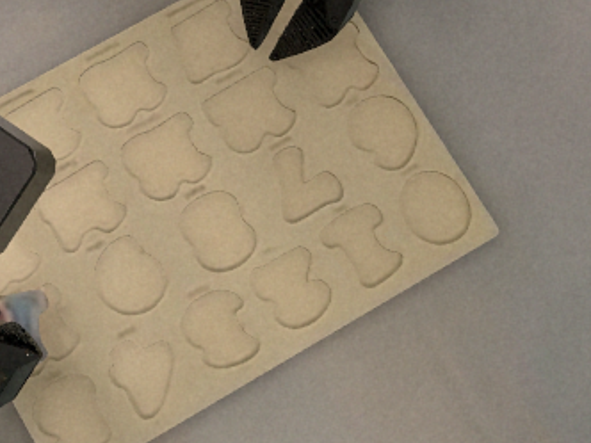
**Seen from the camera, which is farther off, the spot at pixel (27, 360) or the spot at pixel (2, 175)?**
The spot at pixel (27, 360).

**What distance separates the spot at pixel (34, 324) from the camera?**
Approx. 59.0 cm.

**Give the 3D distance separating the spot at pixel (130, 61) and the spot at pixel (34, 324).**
Approx. 17.3 cm.

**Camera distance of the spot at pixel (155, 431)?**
Approx. 61.3 cm.

